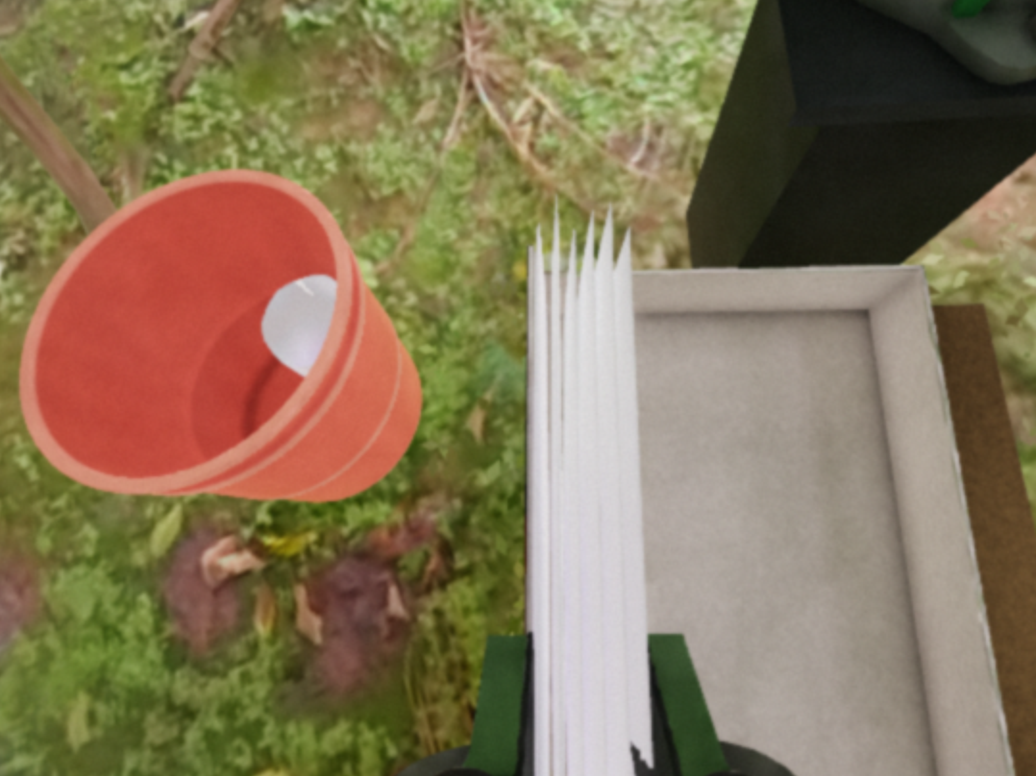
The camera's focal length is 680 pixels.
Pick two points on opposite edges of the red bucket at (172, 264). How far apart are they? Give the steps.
Real size ≈ 27.6 cm
Edges: (216, 493), (228, 169)
Size in the image = sqrt((228 - 216)^2 + (493 - 169)^2) = 324 px
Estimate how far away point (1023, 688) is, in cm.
30.3
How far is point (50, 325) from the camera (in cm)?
56.6
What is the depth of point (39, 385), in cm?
54.1
